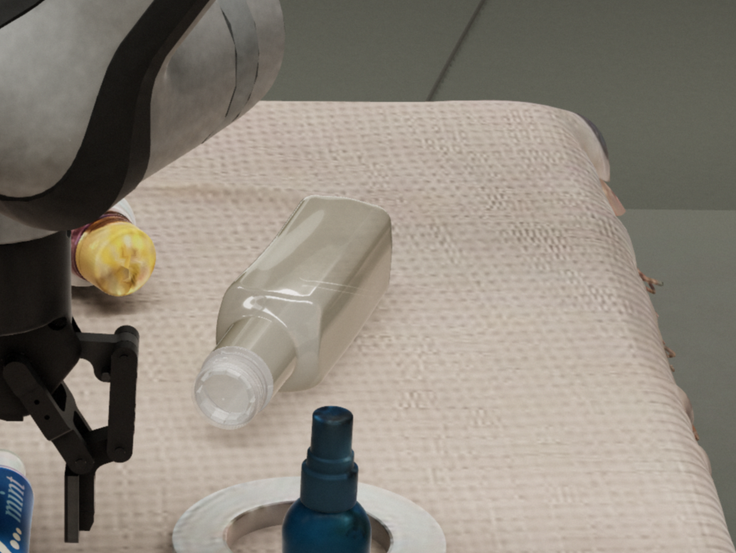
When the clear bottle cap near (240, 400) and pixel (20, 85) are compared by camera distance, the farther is the clear bottle cap near (240, 400).
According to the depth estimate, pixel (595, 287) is 190 cm from the camera.
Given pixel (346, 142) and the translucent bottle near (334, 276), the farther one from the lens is pixel (346, 142).
